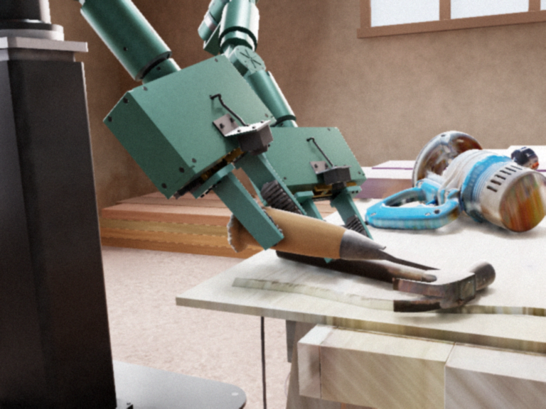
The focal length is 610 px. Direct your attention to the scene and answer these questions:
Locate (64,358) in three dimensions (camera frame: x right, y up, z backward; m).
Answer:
(-0.323, -0.240, -0.940)

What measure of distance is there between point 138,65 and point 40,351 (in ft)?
1.850

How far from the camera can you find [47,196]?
89.9 centimetres

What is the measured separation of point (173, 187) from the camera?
510mm

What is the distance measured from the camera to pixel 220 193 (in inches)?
21.57

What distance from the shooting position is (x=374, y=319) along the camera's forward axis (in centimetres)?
60.0

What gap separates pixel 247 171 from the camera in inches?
23.26

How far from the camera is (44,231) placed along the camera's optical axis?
35.27 inches

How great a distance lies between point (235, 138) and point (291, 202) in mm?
83

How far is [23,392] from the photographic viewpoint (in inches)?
37.66

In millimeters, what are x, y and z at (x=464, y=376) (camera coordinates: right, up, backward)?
(161, -145, -510)

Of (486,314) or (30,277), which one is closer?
(486,314)

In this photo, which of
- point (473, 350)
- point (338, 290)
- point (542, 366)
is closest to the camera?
point (542, 366)

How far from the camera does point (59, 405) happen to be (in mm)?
937

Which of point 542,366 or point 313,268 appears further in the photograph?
point 313,268

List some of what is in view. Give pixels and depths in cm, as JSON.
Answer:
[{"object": "wooden handled chisel", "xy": [328, 239], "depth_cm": 53.9}]

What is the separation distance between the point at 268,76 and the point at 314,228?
0.329 meters

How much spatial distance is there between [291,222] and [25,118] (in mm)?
499
